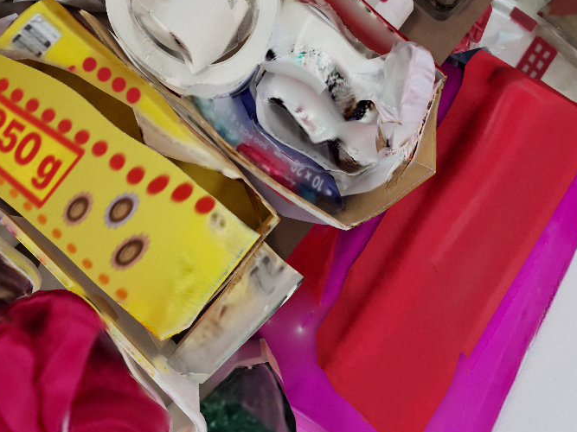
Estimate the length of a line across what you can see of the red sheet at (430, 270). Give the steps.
Actual size: about 47.3 cm
Edges: (349, 403), (545, 83)
Size in pixels = sqrt((545 - 349)^2 + (403 - 83)^2) = 375 px
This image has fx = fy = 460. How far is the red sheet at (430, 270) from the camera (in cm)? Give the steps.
Depth = focal length * actual size / size in pixels = 460 * 47.3 / 375 = 58.0 cm
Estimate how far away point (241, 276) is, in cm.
31.2
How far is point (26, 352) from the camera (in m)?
0.24
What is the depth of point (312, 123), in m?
0.33
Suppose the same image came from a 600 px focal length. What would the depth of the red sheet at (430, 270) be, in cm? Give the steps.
Depth = focal length * actual size / size in pixels = 600 * 47.3 / 375 = 75.7 cm
